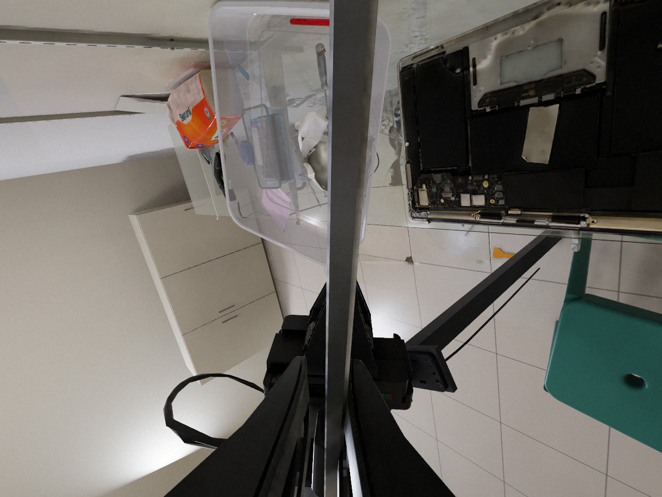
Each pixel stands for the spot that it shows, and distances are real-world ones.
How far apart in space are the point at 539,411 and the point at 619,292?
0.674 meters

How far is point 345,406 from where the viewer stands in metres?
0.069

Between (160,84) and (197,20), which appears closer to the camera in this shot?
(197,20)

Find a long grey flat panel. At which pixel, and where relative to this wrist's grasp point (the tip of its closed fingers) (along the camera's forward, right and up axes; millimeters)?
(344,40), offset (-63, 3, 58)

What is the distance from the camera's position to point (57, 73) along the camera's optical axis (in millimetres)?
588

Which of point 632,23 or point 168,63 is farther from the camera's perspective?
point 168,63

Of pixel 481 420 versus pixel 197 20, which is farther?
pixel 481 420

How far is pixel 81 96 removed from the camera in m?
0.744

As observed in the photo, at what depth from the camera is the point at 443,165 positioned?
39.6 cm

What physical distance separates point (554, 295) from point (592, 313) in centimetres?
54.6

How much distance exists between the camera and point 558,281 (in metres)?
1.147

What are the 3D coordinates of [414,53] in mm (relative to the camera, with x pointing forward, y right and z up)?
(378, 101, 236)

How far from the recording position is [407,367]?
0.219 m

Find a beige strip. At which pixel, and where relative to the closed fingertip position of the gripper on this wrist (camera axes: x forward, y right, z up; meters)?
(535,131), offset (0.216, 0.203, 0.153)

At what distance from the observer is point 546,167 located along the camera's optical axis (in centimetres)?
31.3

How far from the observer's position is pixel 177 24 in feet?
1.612

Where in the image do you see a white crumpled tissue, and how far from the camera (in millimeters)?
[310,132], 497 millimeters

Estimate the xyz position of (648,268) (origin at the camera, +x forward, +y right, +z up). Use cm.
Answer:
(94.6, 95.9, -6.2)

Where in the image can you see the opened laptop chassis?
(523, 195)

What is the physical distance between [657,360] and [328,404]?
2.934 ft

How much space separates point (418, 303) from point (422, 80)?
1.469 meters
